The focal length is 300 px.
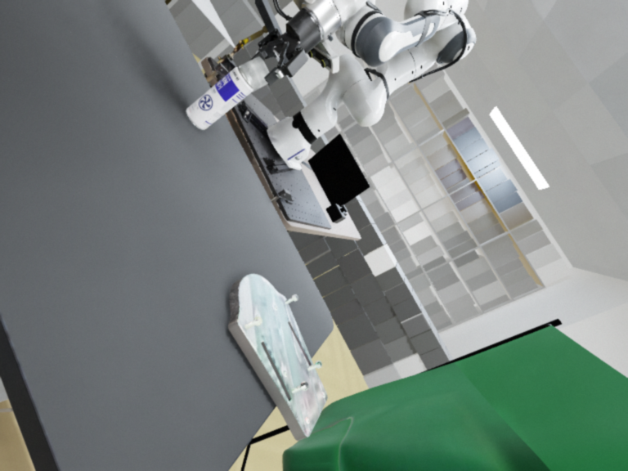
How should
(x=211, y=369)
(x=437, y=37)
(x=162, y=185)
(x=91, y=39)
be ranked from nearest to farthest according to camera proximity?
(x=211, y=369) < (x=162, y=185) < (x=91, y=39) < (x=437, y=37)

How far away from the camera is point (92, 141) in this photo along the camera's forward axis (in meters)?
0.43

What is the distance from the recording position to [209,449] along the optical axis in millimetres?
345

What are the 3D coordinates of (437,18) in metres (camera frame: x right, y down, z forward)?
(0.309, -0.545, 0.764)

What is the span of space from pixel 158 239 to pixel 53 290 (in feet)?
0.53

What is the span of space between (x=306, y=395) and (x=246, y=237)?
0.34m

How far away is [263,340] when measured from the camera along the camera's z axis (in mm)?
500

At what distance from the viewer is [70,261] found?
0.32m

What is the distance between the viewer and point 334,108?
41.19 inches

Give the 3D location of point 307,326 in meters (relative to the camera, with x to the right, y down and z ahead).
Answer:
(-0.016, 0.211, 0.705)

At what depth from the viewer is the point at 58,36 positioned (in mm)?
479

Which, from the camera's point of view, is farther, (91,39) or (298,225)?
(298,225)

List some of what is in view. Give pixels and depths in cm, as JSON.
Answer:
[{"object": "laptop", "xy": [335, 163], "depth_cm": 165.5}, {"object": "spray can", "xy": [215, 109], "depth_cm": 71.1}, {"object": "board", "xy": [273, 357], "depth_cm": 49.9}]

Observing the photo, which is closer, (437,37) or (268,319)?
(268,319)

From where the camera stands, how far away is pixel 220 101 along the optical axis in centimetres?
70.2

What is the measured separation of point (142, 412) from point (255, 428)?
0.17 metres

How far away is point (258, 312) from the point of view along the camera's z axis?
0.53 m

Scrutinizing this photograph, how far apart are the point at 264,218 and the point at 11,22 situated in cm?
54.4
